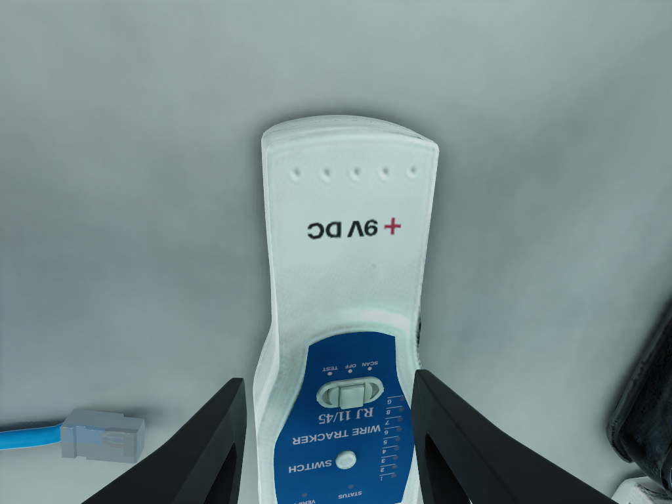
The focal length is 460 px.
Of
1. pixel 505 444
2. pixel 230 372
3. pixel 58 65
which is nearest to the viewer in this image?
pixel 505 444

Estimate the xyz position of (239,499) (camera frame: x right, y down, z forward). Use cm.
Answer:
(-3.7, 9.4, 17.4)

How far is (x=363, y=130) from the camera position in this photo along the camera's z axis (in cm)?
10.3

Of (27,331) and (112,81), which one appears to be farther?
(27,331)

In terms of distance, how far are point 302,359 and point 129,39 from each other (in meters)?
0.087

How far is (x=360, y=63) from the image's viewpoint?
118mm

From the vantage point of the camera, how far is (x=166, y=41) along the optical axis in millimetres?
106

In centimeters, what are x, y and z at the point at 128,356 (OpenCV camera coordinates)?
(-6.3, 3.2, 13.9)

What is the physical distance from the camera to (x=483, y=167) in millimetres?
138

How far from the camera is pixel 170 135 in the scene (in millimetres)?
115

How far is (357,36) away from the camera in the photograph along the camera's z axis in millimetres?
115

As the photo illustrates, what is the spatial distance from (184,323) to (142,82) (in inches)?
2.69

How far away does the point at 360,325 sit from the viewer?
4.66 inches

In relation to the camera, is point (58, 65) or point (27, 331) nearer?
point (58, 65)

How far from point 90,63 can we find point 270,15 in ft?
0.140

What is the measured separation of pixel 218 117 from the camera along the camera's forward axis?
11.6 centimetres

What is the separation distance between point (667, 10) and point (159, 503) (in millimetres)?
171
